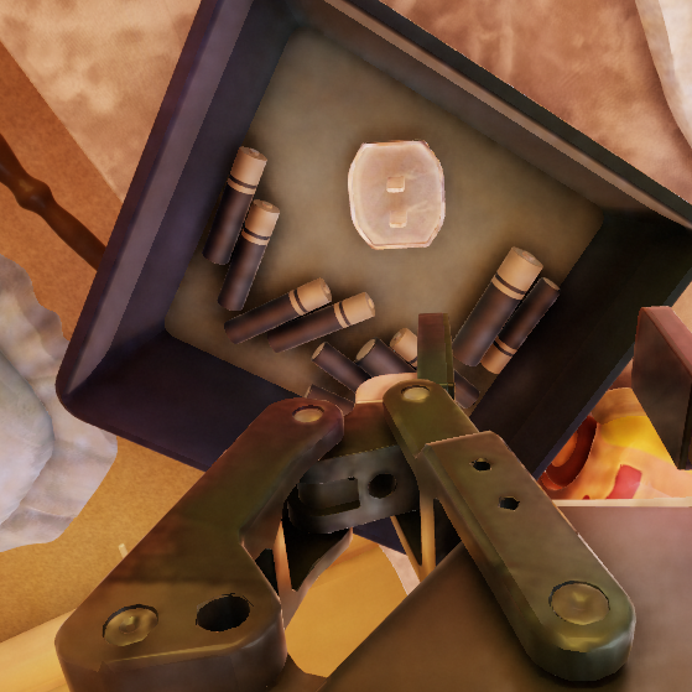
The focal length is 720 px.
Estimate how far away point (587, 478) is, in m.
0.292
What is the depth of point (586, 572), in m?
0.079
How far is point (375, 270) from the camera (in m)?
0.286
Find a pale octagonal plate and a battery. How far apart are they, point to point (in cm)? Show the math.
Pale octagonal plate: at (405, 192), depth ≈ 27.0 cm
Battery: at (258, 234), depth ≈ 26.7 cm
Gap in the image plane ≈ 5.7 cm
Depth gap = 27.0 − 26.7 = 0.3 cm
Total distance = √(gap in the image plane² + depth gap²) = √(5.7² + 0.3²) = 5.7 cm
